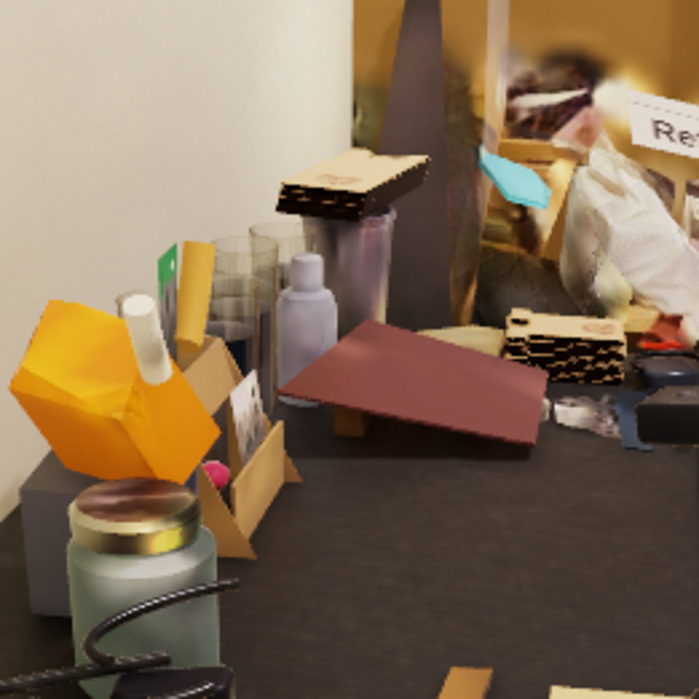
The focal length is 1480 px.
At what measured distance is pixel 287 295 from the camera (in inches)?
51.89

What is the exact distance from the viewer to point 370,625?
0.959 m

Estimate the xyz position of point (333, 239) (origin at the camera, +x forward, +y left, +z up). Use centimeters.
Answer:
(141.9, 1.4, 10.2)

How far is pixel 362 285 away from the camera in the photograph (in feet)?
4.716

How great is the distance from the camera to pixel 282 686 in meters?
0.888

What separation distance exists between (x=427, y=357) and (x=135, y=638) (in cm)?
55.8

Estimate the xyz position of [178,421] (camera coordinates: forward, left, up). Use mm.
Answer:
(941, 106, -46)

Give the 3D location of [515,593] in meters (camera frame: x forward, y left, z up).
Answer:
(1.000, -0.113, -0.166)

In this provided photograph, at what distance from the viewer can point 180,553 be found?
85.0cm

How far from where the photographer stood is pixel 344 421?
1.266 m

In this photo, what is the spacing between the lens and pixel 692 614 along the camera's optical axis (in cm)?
97.0

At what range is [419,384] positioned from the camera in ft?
4.214

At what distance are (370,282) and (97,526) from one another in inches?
25.36

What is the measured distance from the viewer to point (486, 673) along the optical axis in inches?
34.79
